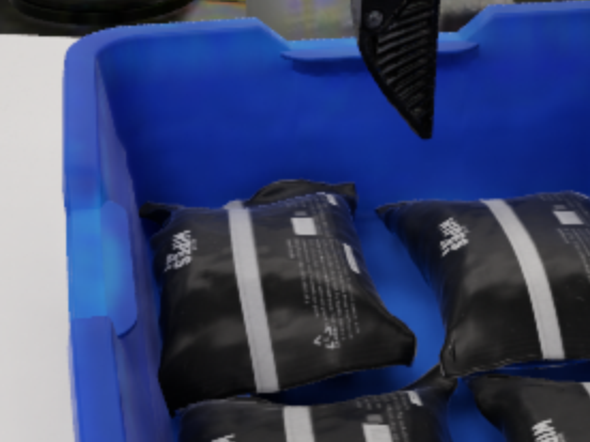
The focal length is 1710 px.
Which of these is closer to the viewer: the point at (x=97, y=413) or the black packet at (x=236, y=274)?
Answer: The point at (x=97, y=413)
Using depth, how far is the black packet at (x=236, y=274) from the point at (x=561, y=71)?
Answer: 6.9 inches
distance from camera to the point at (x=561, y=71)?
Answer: 26.1 inches
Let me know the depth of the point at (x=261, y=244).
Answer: 22.8 inches
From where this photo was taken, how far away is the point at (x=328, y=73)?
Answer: 25.7 inches
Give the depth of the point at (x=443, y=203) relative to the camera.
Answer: 24.4 inches
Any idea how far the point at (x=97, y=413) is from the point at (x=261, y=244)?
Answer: 6.4 inches
